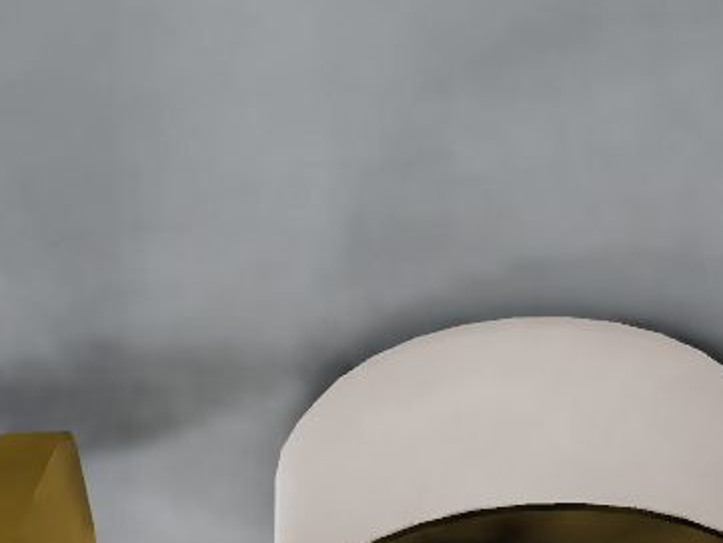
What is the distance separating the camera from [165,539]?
118mm

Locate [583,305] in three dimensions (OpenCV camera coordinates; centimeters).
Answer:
(1.4, 0.2, 9.5)

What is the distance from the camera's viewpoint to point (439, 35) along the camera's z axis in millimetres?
79

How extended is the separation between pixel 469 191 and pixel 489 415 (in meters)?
0.014

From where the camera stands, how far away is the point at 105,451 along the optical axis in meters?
0.108

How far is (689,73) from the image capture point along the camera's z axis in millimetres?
80

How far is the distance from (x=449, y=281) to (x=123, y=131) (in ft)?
0.075

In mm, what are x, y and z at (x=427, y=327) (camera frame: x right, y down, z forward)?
(4, 4, 97)

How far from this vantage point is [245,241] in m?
0.091

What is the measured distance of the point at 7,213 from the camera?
3.53 inches

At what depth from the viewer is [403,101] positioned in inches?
3.24

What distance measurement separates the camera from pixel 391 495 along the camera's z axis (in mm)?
91

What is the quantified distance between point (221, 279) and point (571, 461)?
24 millimetres

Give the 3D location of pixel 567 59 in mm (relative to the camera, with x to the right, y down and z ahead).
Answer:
(11, -11, 80)

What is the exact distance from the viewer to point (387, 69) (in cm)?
8.0

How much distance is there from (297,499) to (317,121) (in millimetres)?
28

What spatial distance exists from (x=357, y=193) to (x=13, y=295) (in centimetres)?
2.4
